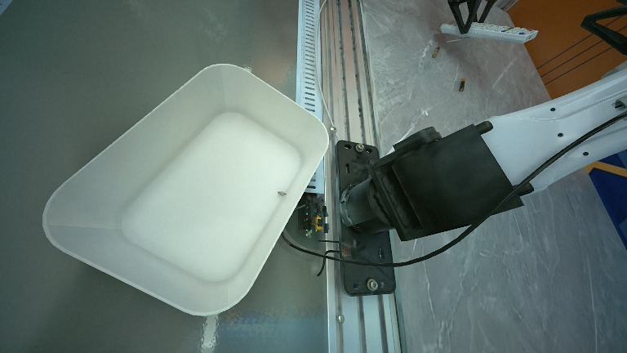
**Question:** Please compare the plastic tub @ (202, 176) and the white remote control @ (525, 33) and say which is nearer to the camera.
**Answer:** plastic tub

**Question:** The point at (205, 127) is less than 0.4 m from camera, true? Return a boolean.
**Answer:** True

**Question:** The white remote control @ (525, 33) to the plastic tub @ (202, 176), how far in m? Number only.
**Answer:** 0.642

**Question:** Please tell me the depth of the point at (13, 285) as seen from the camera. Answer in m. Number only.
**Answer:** 0.173

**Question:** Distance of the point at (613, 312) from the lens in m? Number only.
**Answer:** 0.413

